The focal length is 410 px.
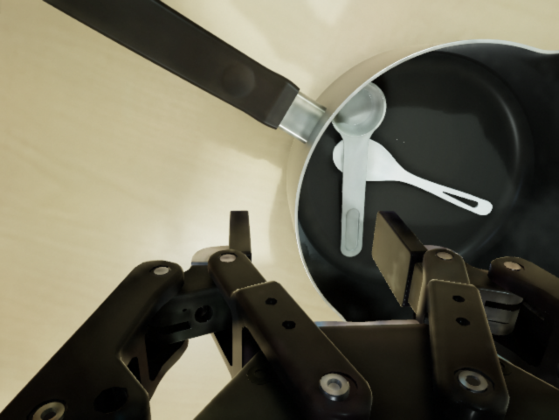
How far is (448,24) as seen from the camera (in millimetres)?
304

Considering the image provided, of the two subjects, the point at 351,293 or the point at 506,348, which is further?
the point at 351,293

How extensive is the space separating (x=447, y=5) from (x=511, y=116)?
10.0 centimetres

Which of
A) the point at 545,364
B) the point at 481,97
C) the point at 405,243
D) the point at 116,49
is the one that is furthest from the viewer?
the point at 481,97

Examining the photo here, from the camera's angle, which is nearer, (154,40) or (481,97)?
(154,40)

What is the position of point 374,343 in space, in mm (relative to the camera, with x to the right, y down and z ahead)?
(21, 30, 92)

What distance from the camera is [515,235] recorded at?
1.110ft

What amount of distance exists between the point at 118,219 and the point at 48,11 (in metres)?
0.160

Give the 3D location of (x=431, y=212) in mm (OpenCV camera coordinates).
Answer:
(131, 2, 352)

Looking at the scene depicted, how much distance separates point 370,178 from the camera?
33.3cm

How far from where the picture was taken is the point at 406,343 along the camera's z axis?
0.302 feet

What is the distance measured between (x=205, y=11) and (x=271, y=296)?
0.260m

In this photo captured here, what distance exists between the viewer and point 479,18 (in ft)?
0.995

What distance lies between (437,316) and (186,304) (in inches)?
2.55

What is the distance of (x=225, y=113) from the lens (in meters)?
0.318

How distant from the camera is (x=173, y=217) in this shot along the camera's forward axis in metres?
0.346

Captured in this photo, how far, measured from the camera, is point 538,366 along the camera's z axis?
0.369 feet
